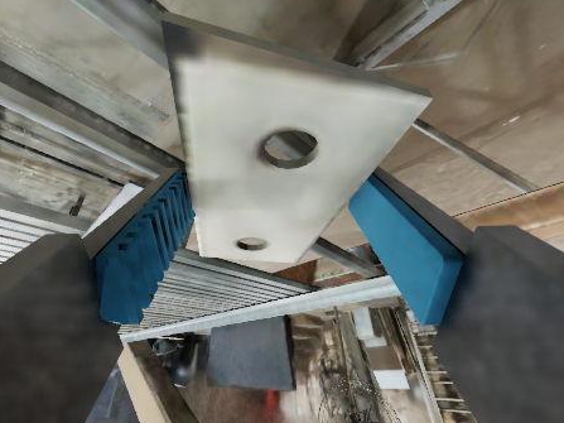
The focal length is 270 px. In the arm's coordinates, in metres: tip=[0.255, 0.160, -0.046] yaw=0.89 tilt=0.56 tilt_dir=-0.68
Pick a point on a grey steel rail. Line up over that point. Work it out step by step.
Grey steel rail: pixel (276, 308)
Where the gripper would land: (267, 113)
Error right in the image ≈ 0.007 m
Error up in the image ≈ -0.368 m
Image right, in the arm's axes = (cos(yaw), sin(yaw)) = (cos(0.89), sin(0.89)) = (0.629, 0.777)
Image up, in the arm's axes = (-sin(yaw), cos(yaw)) = (-0.777, 0.629)
Move = error right · image right + error up · image up = 0.007 · (0.629, 0.777) + (-0.368) · (-0.777, 0.629) = (0.290, -0.226) m
Goal = tip + move = (0.255, 0.160) + (0.290, -0.226) = (0.545, -0.066) m
Length of the move = √(0.290² + (-0.226)²) = 0.368 m
Lined up before the move (within 0.02 m)? 0.368 ≥ 0.02, so no
